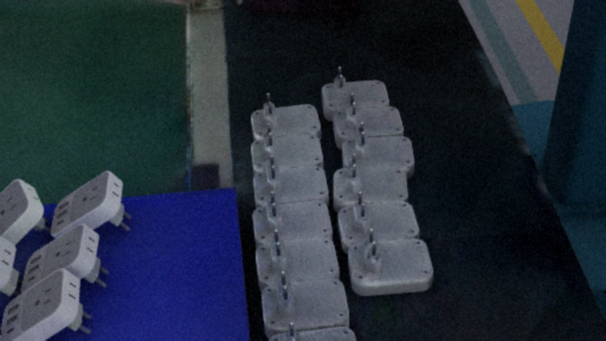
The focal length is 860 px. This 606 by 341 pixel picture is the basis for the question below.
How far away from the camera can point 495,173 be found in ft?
3.385

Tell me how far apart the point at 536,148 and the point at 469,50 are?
60.1 cm

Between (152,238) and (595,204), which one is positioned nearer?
(152,238)

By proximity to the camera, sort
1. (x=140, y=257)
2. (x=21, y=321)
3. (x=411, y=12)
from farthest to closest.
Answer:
1. (x=411, y=12)
2. (x=140, y=257)
3. (x=21, y=321)

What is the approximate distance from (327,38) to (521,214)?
0.440 metres

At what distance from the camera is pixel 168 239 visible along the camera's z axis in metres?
0.947

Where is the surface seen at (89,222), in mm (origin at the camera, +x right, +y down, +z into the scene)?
(-229, 55, 918)

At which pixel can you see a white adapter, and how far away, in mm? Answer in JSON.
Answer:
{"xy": [76, 211], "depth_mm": 931}

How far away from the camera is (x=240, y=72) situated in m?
1.212

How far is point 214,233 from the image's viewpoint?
3.122 ft

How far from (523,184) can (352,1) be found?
0.429 meters

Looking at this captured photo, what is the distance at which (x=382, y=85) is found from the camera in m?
1.140

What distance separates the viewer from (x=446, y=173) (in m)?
1.035

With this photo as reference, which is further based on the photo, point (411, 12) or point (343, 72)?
point (411, 12)

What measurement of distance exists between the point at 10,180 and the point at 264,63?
15.26 inches

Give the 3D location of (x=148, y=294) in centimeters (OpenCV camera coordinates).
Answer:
(-16.0, 12.8, 88.8)

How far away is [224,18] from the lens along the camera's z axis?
1327mm

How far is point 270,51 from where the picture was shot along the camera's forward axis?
1252mm
